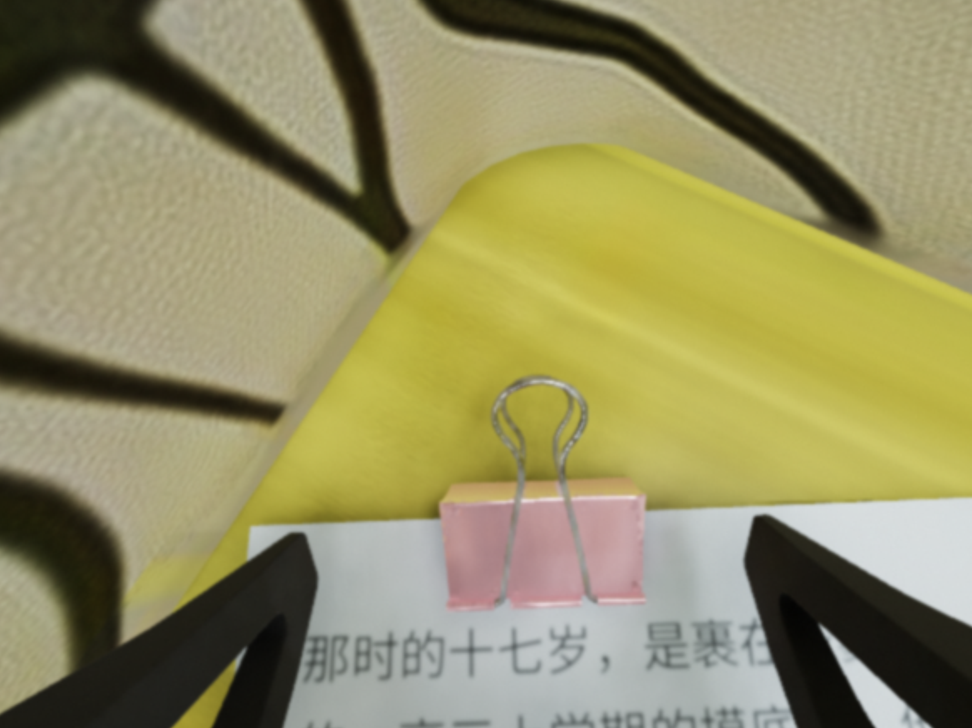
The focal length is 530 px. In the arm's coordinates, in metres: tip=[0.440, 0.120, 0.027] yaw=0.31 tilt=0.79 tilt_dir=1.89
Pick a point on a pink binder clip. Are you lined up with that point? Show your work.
Pink binder clip: at (486, 560)
Where the gripper would land if lowered vertically: (532, 545)
Error right in the picture: about -0.010 m
Error up in the picture: about -0.003 m
Picture right, in the arm's axes = (cos(yaw), sin(yaw)) = (cos(0.31), sin(0.31)) = (0.952, 0.305)
Picture up, in the arm's axes = (-sin(yaw), cos(yaw)) = (-0.305, 0.952)
Move = error right * picture right + error up * picture up = -0.010 * (0.952, 0.305) + (-0.003) * (-0.305, 0.952) = (-0.009, -0.006) m
Target = tip + move = (0.440, 0.120) + (-0.009, -0.006) = (0.431, 0.114) m
Length of the move = sqrt((-0.009)^2 + (-0.006)^2) = 0.011 m
Lined up (within 0.02 m)? 0.011 < 0.02, so yes
